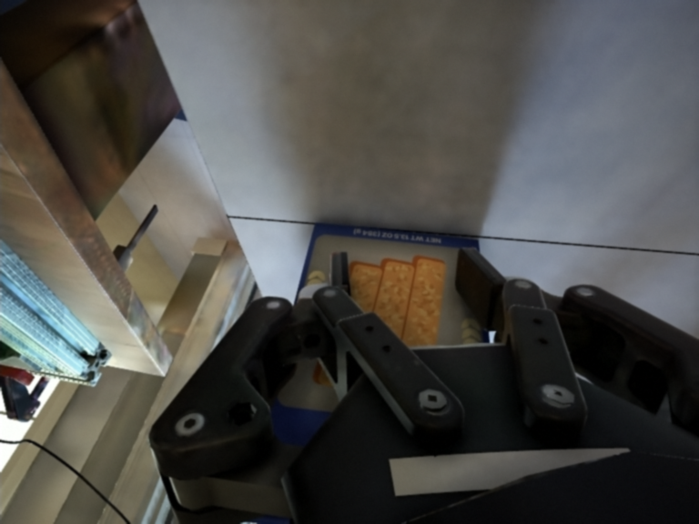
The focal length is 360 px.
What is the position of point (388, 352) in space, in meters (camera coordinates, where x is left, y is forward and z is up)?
(-0.009, 0.086, -0.022)

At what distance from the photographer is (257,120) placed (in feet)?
0.509

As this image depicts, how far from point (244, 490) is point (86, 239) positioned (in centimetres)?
25.5

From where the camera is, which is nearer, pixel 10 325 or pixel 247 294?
pixel 10 325

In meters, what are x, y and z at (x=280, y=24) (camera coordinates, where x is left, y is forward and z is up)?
(0.023, 0.124, 0.081)

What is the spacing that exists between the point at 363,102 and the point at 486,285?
0.085 metres

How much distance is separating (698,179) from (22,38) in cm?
36.9

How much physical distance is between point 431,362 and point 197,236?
149.3 centimetres

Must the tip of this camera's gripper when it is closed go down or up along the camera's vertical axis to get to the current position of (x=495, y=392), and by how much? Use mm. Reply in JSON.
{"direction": "down", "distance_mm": 27}

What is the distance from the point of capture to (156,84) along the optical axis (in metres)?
0.329

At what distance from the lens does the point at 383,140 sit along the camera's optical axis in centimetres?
15.4

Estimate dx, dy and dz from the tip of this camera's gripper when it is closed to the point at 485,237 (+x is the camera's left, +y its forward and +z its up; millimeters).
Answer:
(-48, 20, 15)

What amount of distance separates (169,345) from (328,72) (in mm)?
1234

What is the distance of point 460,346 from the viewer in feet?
0.326

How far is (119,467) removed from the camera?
96.2 centimetres

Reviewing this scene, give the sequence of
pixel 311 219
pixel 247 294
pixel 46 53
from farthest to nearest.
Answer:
pixel 247 294 > pixel 46 53 > pixel 311 219

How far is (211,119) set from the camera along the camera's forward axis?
158mm

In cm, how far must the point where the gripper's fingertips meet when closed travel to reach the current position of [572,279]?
11.1

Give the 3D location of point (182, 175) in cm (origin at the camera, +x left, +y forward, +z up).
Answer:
(54.8, 118.9, 28.5)

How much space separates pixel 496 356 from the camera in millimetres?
94

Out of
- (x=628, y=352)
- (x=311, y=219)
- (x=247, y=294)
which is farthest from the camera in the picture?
(x=247, y=294)

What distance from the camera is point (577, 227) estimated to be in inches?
7.00

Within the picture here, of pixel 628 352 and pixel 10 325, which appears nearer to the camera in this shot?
pixel 628 352

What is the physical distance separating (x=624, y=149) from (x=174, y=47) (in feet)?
0.582

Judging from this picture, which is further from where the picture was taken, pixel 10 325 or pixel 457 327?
pixel 10 325

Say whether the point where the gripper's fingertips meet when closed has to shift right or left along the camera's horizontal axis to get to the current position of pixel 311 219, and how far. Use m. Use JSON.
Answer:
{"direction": "left", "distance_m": 0.045}

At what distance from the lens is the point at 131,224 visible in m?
1.444
